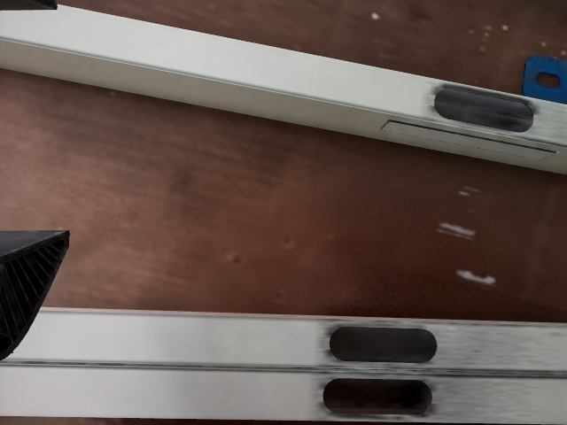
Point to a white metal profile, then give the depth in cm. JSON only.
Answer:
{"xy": [83, 41], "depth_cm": 25.8}

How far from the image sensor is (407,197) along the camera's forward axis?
305mm

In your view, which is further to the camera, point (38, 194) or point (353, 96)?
point (38, 194)

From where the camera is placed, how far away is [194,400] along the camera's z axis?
0.804 ft

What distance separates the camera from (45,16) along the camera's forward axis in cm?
25.8

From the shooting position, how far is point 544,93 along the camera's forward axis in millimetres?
316

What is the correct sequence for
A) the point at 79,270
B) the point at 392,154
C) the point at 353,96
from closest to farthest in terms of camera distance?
1. the point at 353,96
2. the point at 79,270
3. the point at 392,154

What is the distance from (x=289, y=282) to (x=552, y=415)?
4.82 inches

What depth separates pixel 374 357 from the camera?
28.0cm

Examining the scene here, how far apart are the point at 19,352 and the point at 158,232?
79mm

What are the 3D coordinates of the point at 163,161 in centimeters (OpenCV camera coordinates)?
(-5.5, -2.4, 29.6)

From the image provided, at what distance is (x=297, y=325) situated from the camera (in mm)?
252

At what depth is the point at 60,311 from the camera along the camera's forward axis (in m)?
0.244

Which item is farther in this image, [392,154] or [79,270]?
[392,154]

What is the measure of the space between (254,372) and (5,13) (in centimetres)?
17.4

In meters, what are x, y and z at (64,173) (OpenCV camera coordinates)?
(-0.100, -0.018, 0.291)

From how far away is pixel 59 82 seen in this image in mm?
296

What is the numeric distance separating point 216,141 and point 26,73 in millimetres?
93
